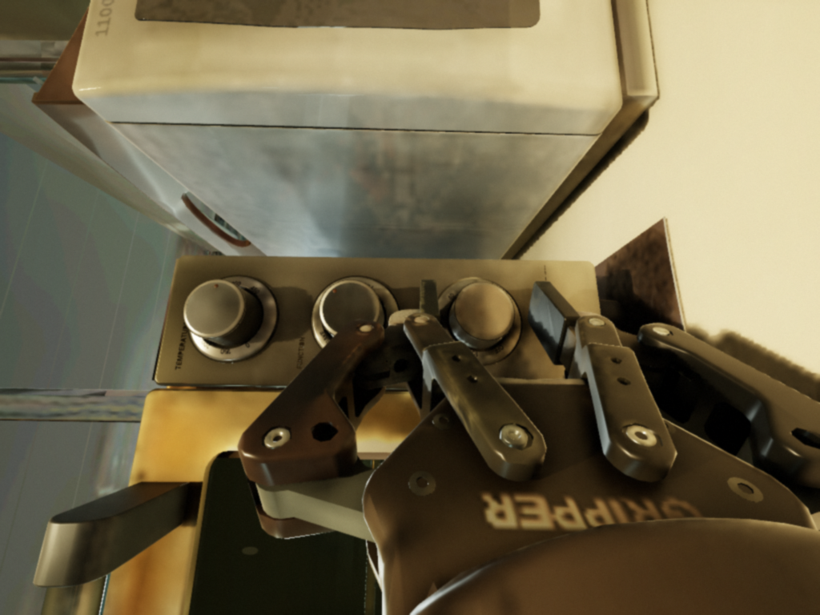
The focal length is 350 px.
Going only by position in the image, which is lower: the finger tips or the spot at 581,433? the spot at 581,433
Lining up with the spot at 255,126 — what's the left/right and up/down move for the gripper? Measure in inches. left: 4.8, up: 2.9
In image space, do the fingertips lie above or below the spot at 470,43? below
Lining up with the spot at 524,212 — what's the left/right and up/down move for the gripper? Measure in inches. right: 2.3, up: 0.4
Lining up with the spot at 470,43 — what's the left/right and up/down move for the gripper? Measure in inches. left: 0.2, up: 4.3
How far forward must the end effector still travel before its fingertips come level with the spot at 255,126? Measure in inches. 2.7
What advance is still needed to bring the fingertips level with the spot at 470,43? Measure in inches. 2.4
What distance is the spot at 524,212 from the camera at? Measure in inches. 11.3
